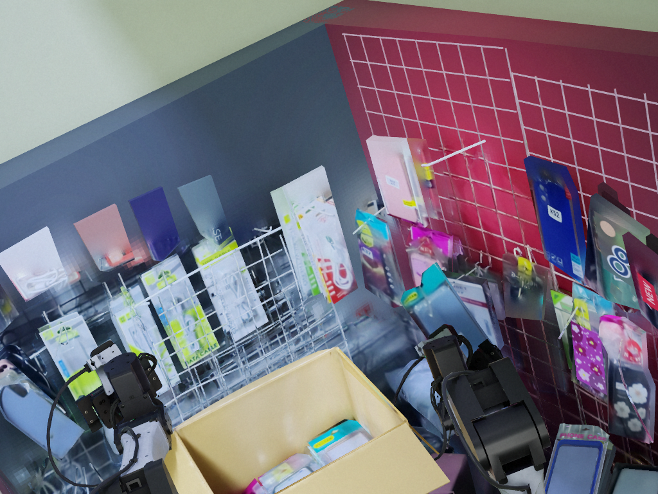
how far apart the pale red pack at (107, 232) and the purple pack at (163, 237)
0.10 m
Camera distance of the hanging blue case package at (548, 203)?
1.38 m
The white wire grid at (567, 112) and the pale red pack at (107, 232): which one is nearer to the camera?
The white wire grid
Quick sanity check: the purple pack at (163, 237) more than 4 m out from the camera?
No
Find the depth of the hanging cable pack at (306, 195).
1.72 m
